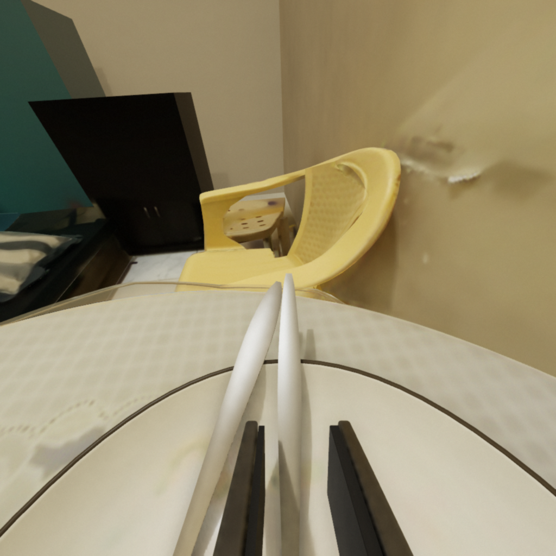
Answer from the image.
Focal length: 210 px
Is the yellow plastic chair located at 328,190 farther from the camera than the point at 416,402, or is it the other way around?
the yellow plastic chair located at 328,190

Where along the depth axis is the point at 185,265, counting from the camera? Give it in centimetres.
77.3 centimetres

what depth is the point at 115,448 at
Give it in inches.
3.4 inches

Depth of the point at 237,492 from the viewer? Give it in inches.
2.1 inches

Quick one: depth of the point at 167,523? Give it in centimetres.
8.4 centimetres

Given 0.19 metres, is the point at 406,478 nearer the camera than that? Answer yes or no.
yes

